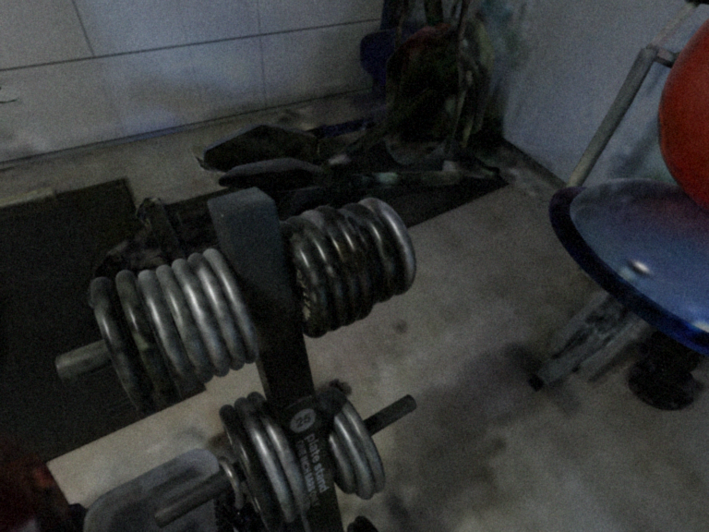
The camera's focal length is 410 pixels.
<question>Which lies at a shorter distance from the camera: the weight equipment seen at (242, 453) or the barbell plate seen at (355, 419)?</question>
<answer>weight equipment</answer>
<question>Say the depth of pixel (201, 240). (Unit: meters) Digits only.</question>
<answer>1.83</answer>
<question>How far apart, point to point, are the barbell plate seen at (355, 419) and the weight equipment seen at (242, 453), in meters? Digits only.</question>
<answer>0.16</answer>
<question>What's the z-distance of pixel (87, 446) from the camera, in meters? Digits only.</question>
<answer>1.26</answer>
<question>Range to pixel (136, 380), in meters? Digits only.</question>
<answer>0.33</answer>
<question>Figure out the depth difference between pixel (6, 359) and the closer pixel (700, 200)
(Unit: meters) Digits only.</question>
<answer>0.44</answer>
<question>What's the camera depth reading for pixel (349, 146), in meters? Digits only.</question>
<answer>1.53</answer>
